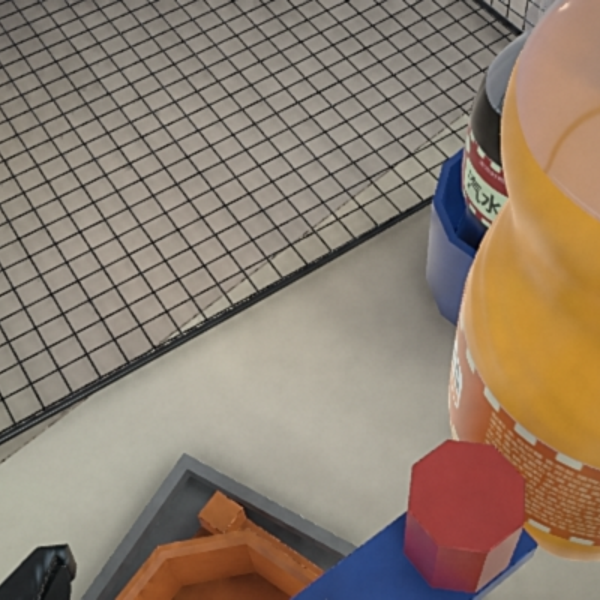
Q: State the lateral offset of the point at (192, 56) with respect to the gripper tips. (in cm)
A: 8.3 cm to the left.
Q: State the lateral offset of the red octagonal prism with respect to the gripper tips. (in cm)
A: 1.2 cm to the right.
Q: State the lateral offset of the black wire rack at (507, 24) with respect to the gripper tips. (in cm)
A: 8.4 cm to the right.
Q: State the lateral offset of the point at (116, 417) with respect to the gripper tips. (in cm)
A: 9.6 cm to the left.
Q: State the lateral offset of the point at (134, 165) with respect to the gripper tips. (in cm)
A: 10.6 cm to the left.
